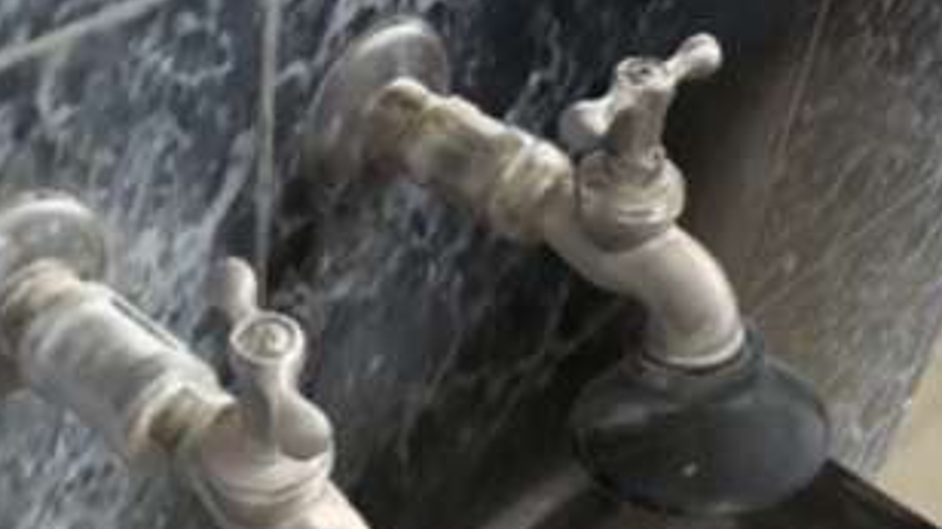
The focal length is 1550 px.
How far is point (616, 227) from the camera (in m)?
0.416
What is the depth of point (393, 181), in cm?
50.2
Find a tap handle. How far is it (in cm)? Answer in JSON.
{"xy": [631, 105], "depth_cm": 39.6}
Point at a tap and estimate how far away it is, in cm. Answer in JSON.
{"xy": [717, 389], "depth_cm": 42.4}
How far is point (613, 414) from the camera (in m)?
0.444
